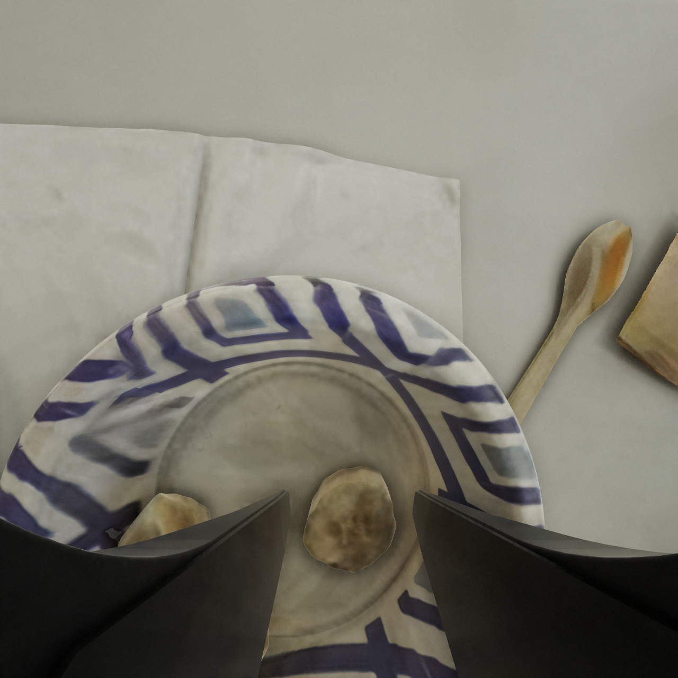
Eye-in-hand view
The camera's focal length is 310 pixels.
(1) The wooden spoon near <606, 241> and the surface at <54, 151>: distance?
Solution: 23.3 cm.
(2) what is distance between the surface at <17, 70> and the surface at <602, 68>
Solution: 25.9 cm.
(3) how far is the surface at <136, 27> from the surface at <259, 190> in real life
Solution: 8.8 cm.
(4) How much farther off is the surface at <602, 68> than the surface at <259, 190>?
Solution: 2.3 cm.
